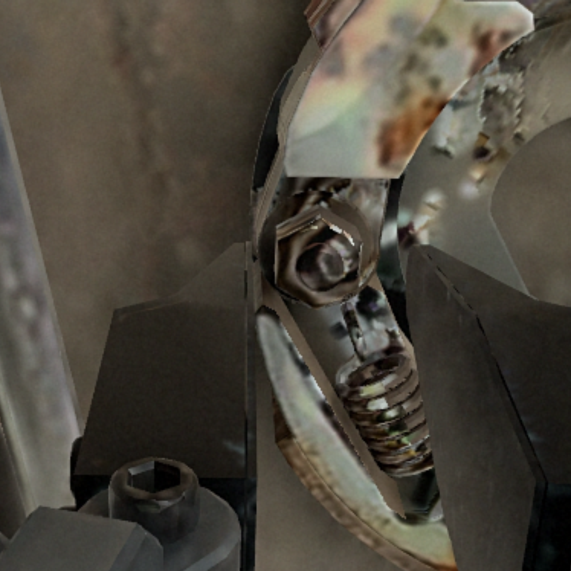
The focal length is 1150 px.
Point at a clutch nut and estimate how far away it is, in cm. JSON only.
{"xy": [315, 249], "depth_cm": 13.4}
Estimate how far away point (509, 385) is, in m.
0.085
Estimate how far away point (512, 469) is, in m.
0.080
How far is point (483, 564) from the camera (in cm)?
8.9
